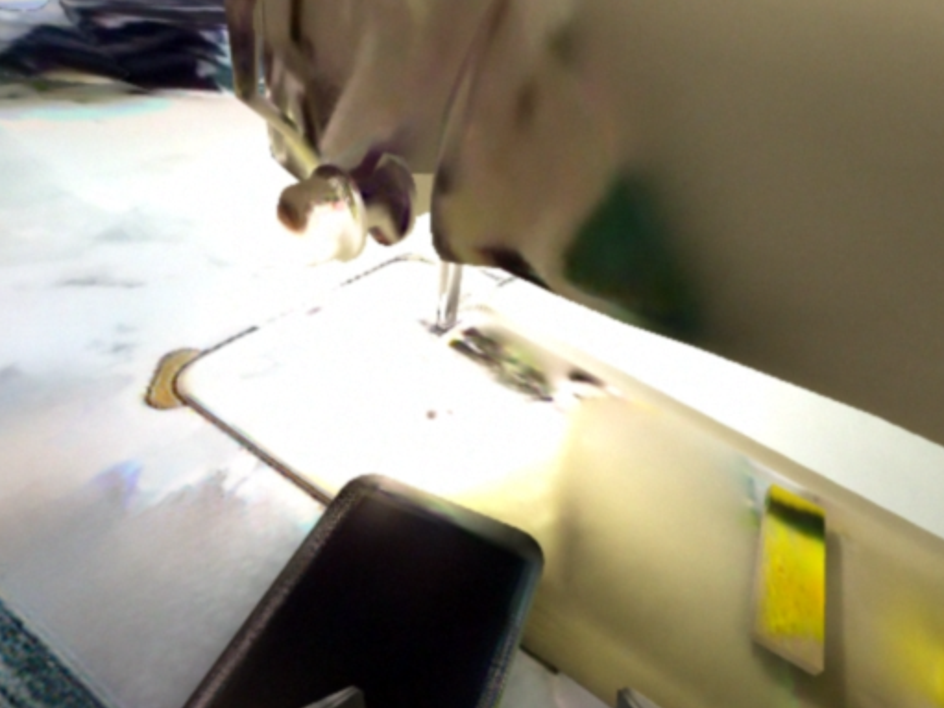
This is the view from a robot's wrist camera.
need to line the fingers up with the small yellow block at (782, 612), which way, left or right?
Answer:
right
How far off are the gripper fingertips from the sewing machine tension knob, in mm? Just the number.
Answer:
127
Gripper tips nearest to the spot at (750, 361) or the spot at (933, 660)?
Answer:
spot at (750, 361)
What is the forward (approach-axis) distance from the jaw tips to the small yellow block, in mm? Just the number.
Answer:
81
